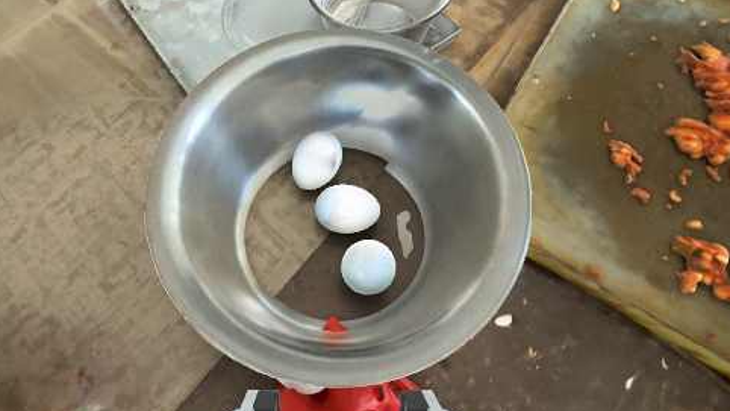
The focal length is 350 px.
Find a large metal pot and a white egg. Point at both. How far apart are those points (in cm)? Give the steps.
Large metal pot: at (486, 166), depth ≈ 24.5 cm
White egg: at (317, 155), depth ≈ 32.3 cm
Gap in the image plane ≈ 12.2 cm
Depth gap = 32.3 - 24.5 = 7.8 cm
Straight-line distance = √(gap in the image plane² + depth gap²) = √(12.2² + 7.8²) = 14.5 cm
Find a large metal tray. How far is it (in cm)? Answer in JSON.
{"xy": [653, 191], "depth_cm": 34.9}
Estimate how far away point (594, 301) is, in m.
0.318
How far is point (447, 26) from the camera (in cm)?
41.1
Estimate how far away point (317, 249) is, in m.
0.340
